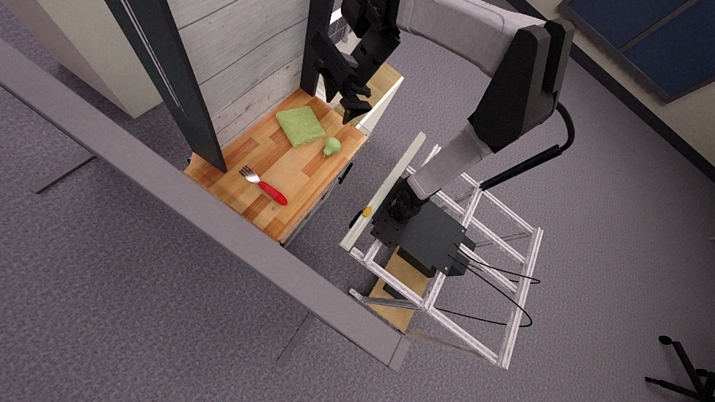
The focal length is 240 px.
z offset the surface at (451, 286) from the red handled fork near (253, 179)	73.8 centimetres.
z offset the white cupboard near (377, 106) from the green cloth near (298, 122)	27.4 centimetres.
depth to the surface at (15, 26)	110.8 centimetres.
